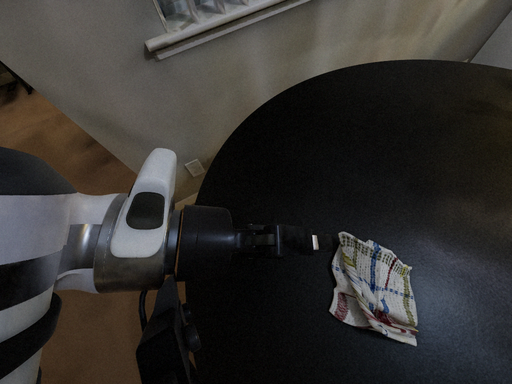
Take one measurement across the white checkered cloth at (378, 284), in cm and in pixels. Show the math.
Actual size ≈ 12.8 cm
Edge pixels: (364, 328), (390, 250)
Size in the image = √((390 − 364)² + (328 − 250)²) = 82 px
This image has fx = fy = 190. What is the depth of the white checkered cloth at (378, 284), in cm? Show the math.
Distance from the camera = focal length × actual size ÷ size in the image = 190 × 12.8 ÷ 82 = 29.7 cm
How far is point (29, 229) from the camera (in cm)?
8.6
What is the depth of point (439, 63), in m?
0.577
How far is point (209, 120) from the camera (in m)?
0.882
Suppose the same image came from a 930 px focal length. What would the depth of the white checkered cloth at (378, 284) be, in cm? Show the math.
Distance from the camera = focal length × actual size ÷ size in the image = 930 × 12.8 ÷ 82 = 145.2 cm
